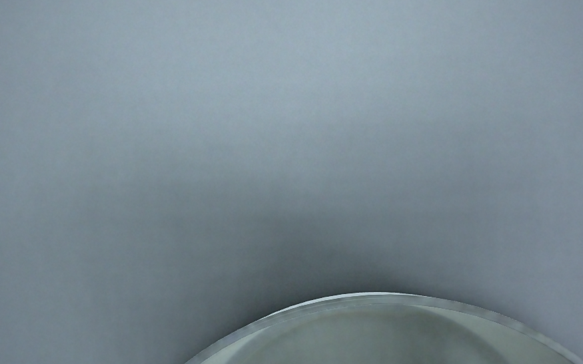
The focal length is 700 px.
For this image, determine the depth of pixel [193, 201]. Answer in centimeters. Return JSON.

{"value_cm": 17.1}

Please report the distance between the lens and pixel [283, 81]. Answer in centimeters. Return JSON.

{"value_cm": 16.7}

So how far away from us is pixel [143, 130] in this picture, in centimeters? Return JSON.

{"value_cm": 16.9}

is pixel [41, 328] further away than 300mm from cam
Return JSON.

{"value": false}

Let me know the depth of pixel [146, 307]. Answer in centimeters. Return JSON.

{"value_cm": 17.5}

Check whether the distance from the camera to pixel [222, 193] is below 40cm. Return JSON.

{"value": true}

